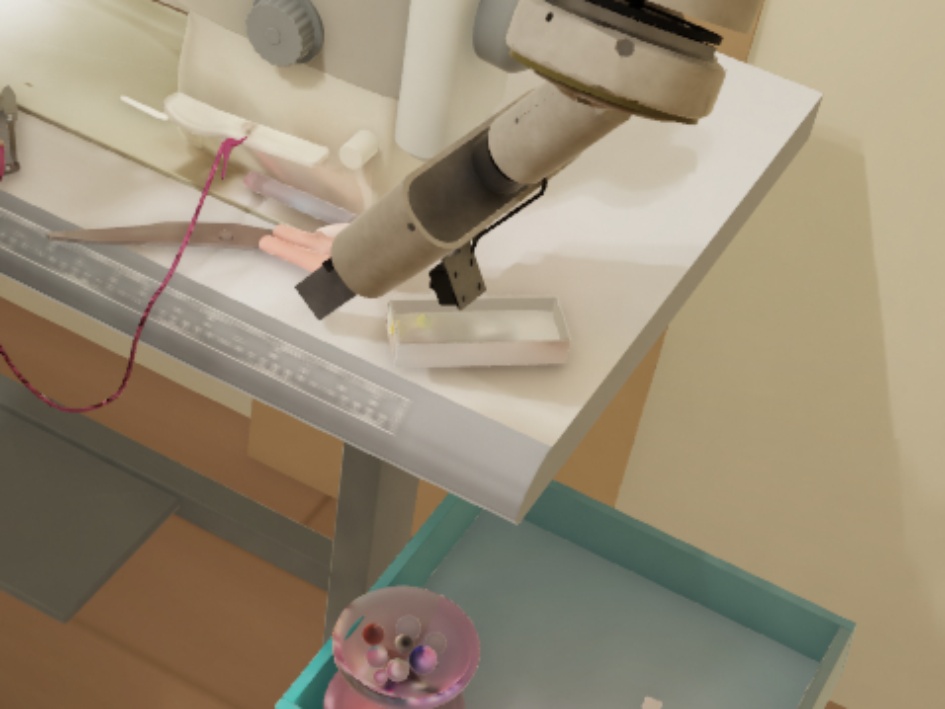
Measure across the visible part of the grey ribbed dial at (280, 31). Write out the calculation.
Actual size ≈ 4.9 cm
Edges: (259, 53), (310, 2)
Size in the image = √((310 - 259)² + (53 - 2)²) = 72 px
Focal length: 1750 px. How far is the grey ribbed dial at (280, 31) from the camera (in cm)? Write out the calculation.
Depth = focal length × actual size / size in the image = 1750 × 4.9 / 72 = 119.1 cm
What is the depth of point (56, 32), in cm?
132.4
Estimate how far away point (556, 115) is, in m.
0.914
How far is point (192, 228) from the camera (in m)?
1.149
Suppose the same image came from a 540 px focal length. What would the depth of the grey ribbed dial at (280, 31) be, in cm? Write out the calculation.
Depth = focal length × actual size / size in the image = 540 × 4.9 / 72 = 36.8 cm
